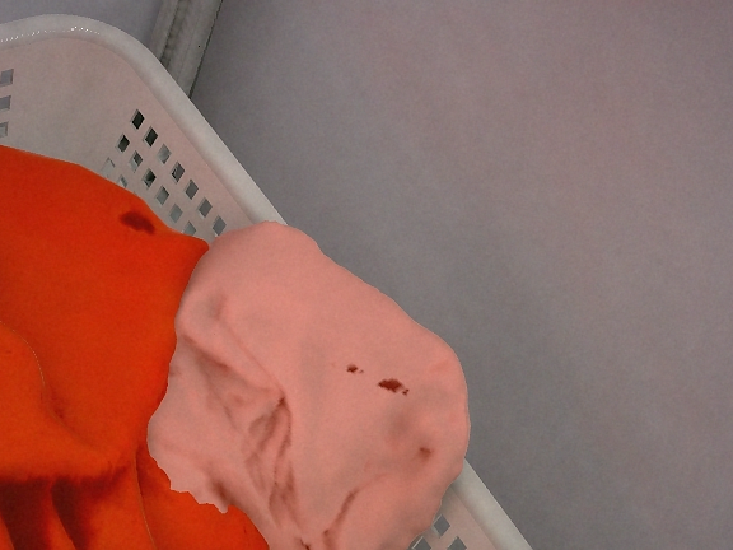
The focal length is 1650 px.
Tell me which of the point at (681, 38) and the point at (404, 167) sits nearer to the lens. point at (681, 38)
I'd like the distance from the camera to the point at (404, 455). Use m. Just the number. 0.613
Give me the range from the camera to the point at (406, 113). Use m. Just the number. 0.692
